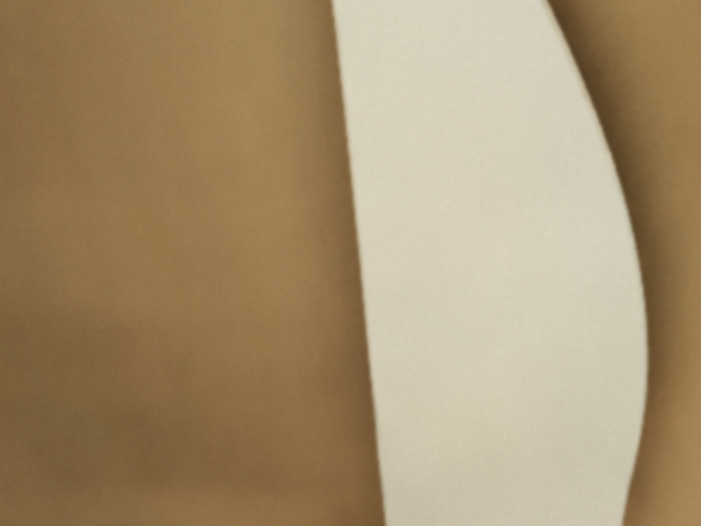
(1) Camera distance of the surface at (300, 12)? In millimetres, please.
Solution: About 99 millimetres
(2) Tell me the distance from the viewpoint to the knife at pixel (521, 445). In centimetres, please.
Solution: About 9.6 centimetres
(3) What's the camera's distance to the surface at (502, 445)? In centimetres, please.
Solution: About 9.7 centimetres
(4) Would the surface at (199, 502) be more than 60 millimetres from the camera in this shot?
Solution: Yep
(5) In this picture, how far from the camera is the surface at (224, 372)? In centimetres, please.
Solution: About 11.6 centimetres
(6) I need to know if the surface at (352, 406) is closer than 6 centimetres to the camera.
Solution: Nope
